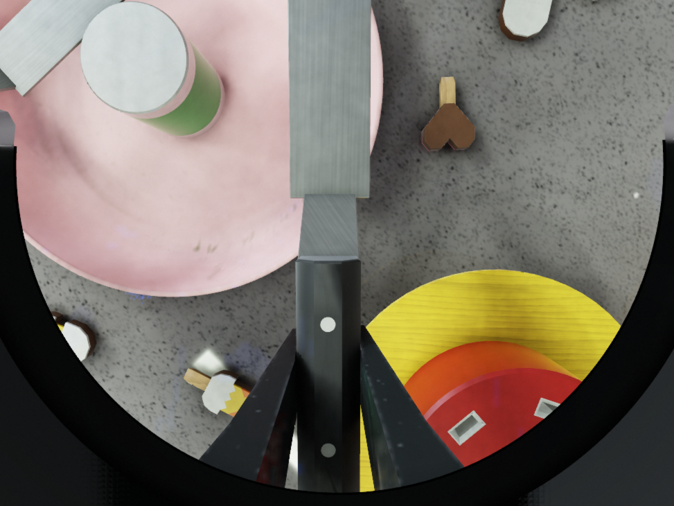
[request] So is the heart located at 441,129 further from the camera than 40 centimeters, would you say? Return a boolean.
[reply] False
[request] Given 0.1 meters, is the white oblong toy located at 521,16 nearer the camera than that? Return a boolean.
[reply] False
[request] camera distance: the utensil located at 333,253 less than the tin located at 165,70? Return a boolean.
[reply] True
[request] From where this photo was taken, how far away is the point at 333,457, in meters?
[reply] 0.107 meters.
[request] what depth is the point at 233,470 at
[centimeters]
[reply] 7.6 centimeters.
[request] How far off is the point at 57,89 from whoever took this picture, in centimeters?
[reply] 23.2 centimeters.
